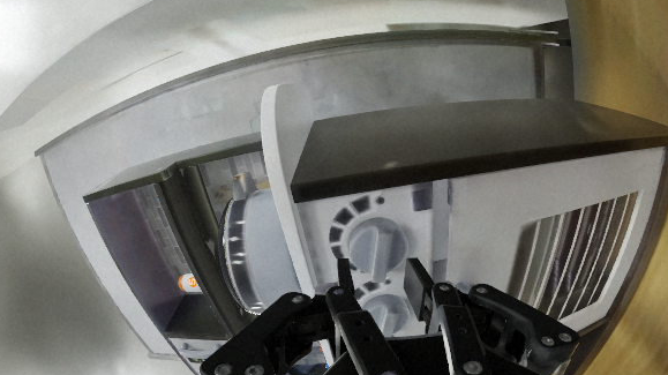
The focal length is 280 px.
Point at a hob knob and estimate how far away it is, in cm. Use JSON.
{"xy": [388, 239], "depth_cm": 17.0}
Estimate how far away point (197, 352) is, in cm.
43.8
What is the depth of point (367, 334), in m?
0.085
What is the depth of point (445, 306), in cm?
9.8
